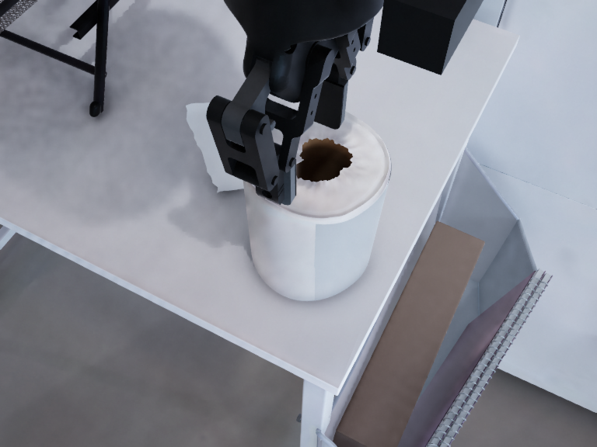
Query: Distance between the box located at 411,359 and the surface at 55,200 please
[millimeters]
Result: 384mm.
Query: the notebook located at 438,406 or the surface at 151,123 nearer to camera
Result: The surface at 151,123.
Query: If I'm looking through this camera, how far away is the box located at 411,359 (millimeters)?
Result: 722mm.
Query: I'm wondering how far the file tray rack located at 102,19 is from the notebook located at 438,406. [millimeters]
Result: 507mm.
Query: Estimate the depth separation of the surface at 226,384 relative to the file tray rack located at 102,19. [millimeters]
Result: 704mm.
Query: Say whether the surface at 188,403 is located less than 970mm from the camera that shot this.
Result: Nope.
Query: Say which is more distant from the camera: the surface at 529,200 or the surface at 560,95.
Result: The surface at 529,200.
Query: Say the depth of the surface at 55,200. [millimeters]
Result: 567mm.
